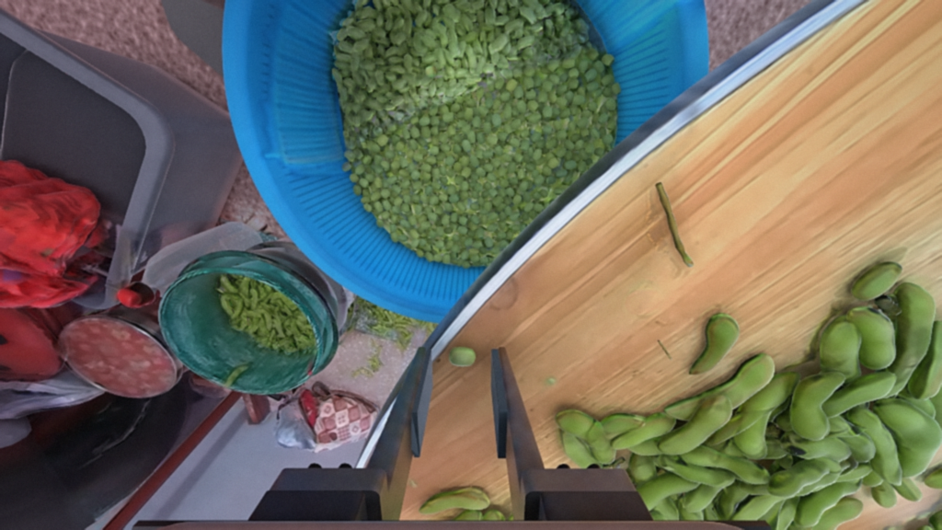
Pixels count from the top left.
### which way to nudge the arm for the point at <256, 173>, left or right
left

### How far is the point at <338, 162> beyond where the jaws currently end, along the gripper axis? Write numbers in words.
two hundred eighty-one millimetres

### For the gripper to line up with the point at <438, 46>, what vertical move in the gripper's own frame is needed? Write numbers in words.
up two hundred thirty-four millimetres

